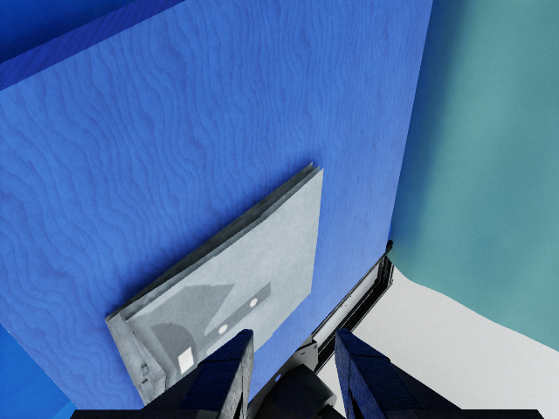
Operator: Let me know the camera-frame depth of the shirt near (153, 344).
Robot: 333 mm
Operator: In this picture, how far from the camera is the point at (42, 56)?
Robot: 215 mm
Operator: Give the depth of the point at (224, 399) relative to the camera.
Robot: 119 mm
